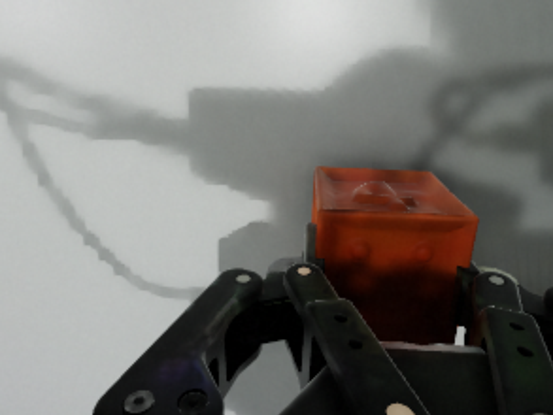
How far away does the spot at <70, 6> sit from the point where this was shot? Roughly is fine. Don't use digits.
seventeen centimetres
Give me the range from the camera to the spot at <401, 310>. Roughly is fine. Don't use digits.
fourteen centimetres
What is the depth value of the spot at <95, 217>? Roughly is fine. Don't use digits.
twenty-one centimetres
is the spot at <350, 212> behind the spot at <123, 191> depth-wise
no
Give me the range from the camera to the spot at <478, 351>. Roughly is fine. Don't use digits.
nine centimetres
